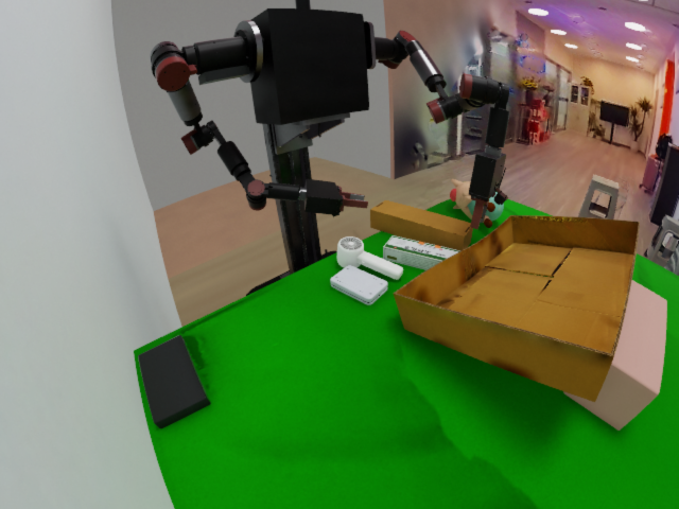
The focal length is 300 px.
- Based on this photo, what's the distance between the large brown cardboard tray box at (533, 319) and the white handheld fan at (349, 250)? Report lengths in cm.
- The large brown cardboard tray box at (533, 319) and the white handheld fan at (349, 250) are 38.8 cm apart.
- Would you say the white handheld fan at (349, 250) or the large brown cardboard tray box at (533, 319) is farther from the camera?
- Of the white handheld fan at (349, 250) and the large brown cardboard tray box at (533, 319), the one with the larger depth is the white handheld fan.
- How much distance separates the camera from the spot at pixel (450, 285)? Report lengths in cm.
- Seen from the camera, the spot at pixel (450, 285) lies at a depth of 55.9 cm.
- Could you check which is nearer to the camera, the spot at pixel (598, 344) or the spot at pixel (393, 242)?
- Between the spot at pixel (393, 242) and the spot at pixel (598, 344), the nearer to the camera turns out to be the spot at pixel (598, 344).
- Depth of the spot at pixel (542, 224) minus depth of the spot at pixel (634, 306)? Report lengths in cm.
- Seen from the camera, the spot at pixel (542, 224) lies further off than the spot at pixel (634, 306) by about 28.4 cm.
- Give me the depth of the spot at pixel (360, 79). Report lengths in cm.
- The distance from the camera to the spot at pixel (360, 79) comes out to 73.4 cm.
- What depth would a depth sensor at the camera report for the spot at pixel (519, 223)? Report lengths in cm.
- The distance from the camera to the spot at pixel (519, 223) is 66.0 cm.
